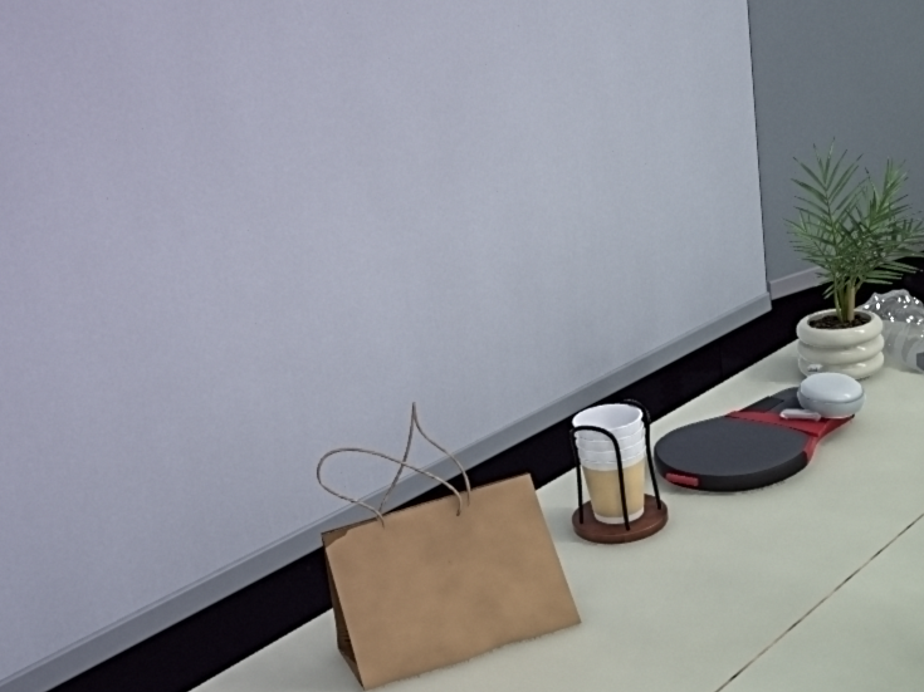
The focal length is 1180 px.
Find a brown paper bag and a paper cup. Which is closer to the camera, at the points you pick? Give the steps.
Brown paper bag: at (490, 577), depth ≈ 107.6 cm
Paper cup: at (614, 417), depth ≈ 127.3 cm
Depths: 107.6 < 127.3
Closer to the camera: brown paper bag
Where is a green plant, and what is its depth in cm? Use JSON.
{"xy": [826, 335], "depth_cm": 155.3}
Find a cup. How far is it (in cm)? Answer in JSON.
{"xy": [609, 505], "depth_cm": 124.7}
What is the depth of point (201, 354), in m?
1.361
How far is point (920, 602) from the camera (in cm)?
105.5
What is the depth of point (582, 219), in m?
1.783
